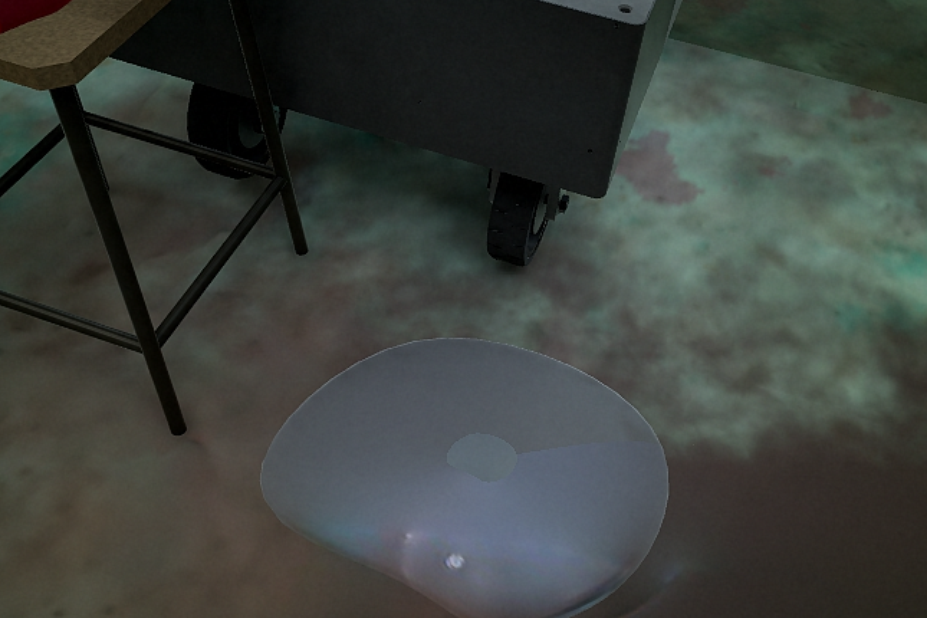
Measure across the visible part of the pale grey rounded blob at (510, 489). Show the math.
Physical span ≈ 32.6 cm
Opposite edges: (317, 390), (643, 558)
Span in the image = sqrt((643 - 317)^2 + (558 - 390)^2) = 367 px
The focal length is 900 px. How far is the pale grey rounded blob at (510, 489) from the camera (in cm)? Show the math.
Distance from the camera = focal length * physical span / span in the image = 900 * 32.6 / 367 = 79.9 cm
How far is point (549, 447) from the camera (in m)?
0.79
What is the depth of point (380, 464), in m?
0.76
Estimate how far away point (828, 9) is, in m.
1.53
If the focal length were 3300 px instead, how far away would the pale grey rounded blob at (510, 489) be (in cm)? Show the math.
Distance from the camera = focal length * physical span / span in the image = 3300 * 32.6 / 367 = 293.1 cm
